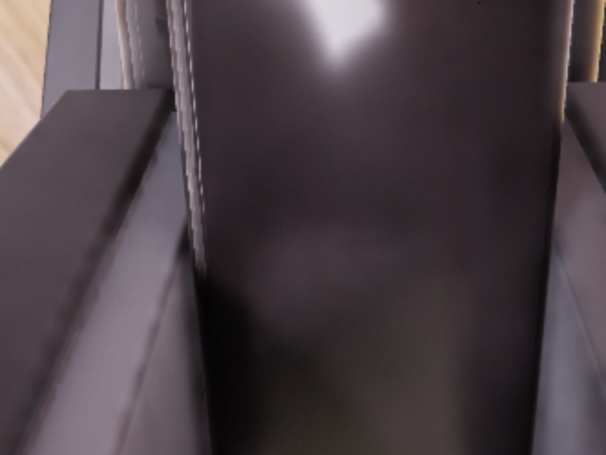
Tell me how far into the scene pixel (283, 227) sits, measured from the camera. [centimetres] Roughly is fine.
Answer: 4 centimetres or so.
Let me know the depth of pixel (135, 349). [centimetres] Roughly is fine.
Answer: Depth: 4 centimetres.
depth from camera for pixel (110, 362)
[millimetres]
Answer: The depth is 37 millimetres.
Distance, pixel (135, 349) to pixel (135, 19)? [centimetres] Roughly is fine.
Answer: 3 centimetres or so.
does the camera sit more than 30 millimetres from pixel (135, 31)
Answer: yes
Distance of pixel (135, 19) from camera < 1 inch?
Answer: no
